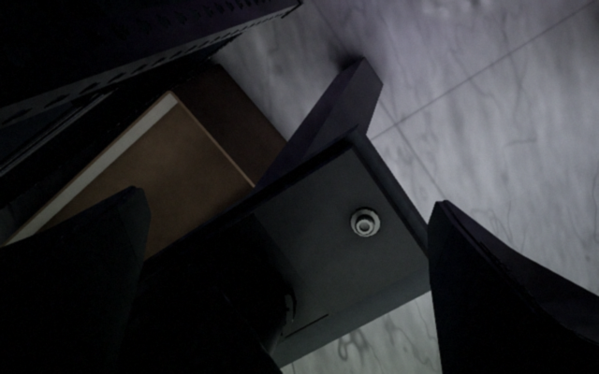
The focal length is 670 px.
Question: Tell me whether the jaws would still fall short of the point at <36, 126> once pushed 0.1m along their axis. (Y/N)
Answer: Y

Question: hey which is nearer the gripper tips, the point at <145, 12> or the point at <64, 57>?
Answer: the point at <64, 57>

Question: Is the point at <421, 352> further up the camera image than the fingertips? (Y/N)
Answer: N

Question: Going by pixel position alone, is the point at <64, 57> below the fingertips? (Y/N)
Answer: N

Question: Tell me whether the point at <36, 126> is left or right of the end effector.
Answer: left

